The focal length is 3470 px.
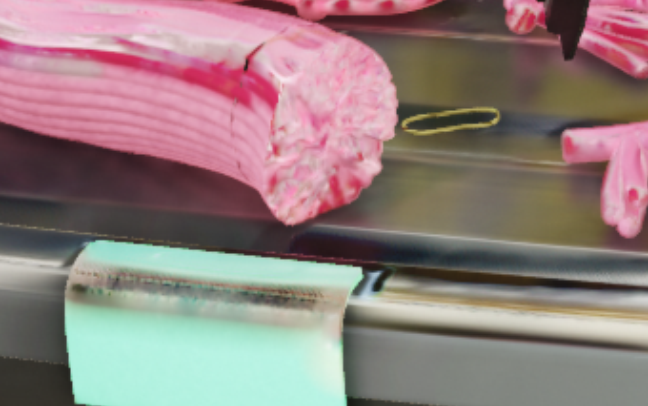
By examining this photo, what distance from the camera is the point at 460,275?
1.189 metres

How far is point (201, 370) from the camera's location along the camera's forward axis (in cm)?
120.6

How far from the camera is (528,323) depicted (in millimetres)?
1163

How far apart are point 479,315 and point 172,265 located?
11.4 cm

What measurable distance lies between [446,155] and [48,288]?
0.173 meters

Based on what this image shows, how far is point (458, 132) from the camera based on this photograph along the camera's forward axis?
1331mm

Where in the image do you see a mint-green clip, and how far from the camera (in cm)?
(172, 307), 120.3 cm

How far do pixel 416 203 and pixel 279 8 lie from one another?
0.232 meters

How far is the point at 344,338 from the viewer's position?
118.3 cm

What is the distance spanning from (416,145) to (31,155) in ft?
0.483

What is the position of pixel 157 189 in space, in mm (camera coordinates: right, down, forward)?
(-62, -5, 1292)

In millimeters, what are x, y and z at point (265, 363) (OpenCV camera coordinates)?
(-20, 55, 1194)

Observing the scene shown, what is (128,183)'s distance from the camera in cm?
129.9

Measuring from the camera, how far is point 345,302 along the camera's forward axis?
3.879 feet

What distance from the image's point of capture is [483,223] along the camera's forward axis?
48.85 inches
